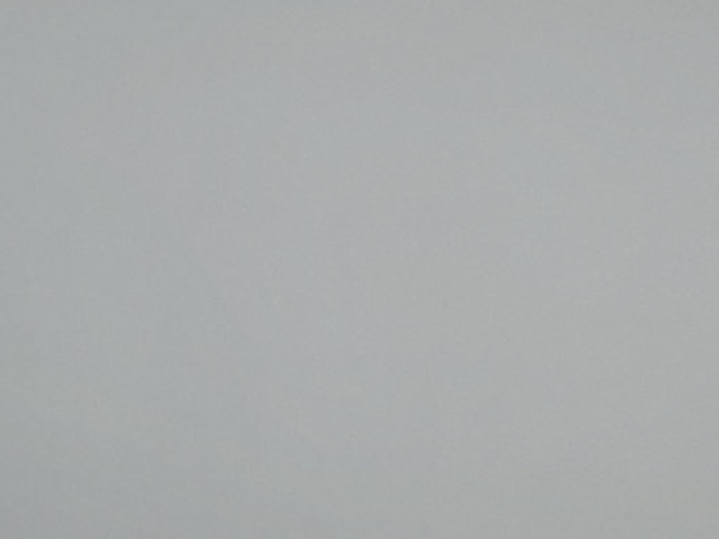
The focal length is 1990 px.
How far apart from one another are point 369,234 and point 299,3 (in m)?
0.035

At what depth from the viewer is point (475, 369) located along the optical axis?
0.954ft

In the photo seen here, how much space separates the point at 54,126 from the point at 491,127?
2.55 inches

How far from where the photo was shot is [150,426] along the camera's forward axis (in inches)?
12.14

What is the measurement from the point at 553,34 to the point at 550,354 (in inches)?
1.89

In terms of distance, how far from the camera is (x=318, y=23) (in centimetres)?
27.6

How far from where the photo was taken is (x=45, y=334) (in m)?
0.307

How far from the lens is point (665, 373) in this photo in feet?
0.931

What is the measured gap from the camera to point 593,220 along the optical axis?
0.277 m

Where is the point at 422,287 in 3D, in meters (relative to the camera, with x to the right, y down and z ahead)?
(0.009, 0.003, 0.288)

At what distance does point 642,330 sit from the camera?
0.925 ft

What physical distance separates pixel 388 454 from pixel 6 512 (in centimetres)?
6.5

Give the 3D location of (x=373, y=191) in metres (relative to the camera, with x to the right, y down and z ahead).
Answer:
(0.002, -0.011, 0.284)

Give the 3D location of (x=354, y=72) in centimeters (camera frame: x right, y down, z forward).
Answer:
(-0.1, -2.8, 27.8)

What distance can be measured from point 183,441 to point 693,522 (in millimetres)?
79

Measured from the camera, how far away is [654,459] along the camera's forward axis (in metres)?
0.289

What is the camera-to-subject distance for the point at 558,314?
0.284 meters

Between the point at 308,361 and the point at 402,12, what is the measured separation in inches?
2.21
